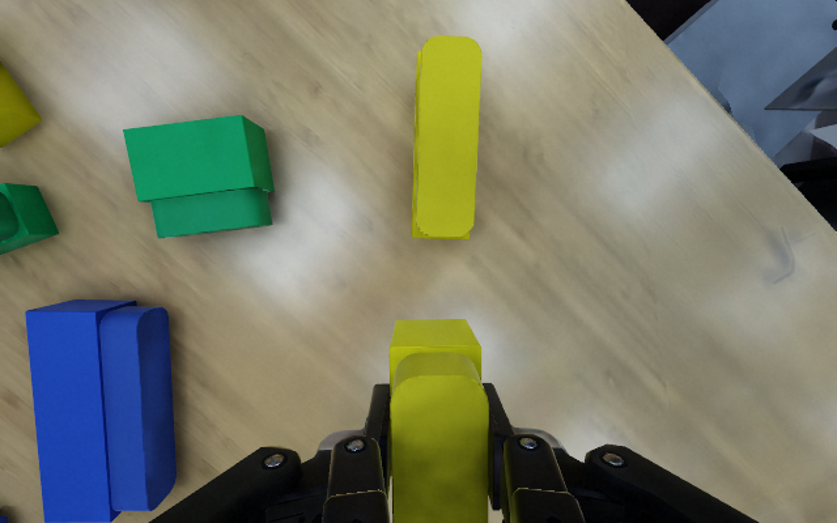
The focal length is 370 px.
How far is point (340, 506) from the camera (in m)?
0.066
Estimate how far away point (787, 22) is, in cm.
80.6
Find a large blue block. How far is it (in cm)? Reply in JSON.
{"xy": [110, 356], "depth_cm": 20.7}
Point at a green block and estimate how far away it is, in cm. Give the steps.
Position in the image: (202, 186)
Opposite edges: (193, 120), (208, 233)
Size in the image = sqrt((208 - 193)^2 + (233 - 120)^2) = 114 px
Physical size ≈ 6.0 cm
Depth = focal length * physical size / size in the image = 370 * 6.0 / 114 = 19.5 cm
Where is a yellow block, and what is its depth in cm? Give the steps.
Position in the image: (450, 449)
Opposite edges: (391, 421), (488, 421)
Size in the image = 488 - 391 = 97 px
Physical size ≈ 2.8 cm
Depth = focal length * physical size / size in the image = 370 * 2.8 / 97 = 10.7 cm
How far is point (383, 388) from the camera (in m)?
0.132
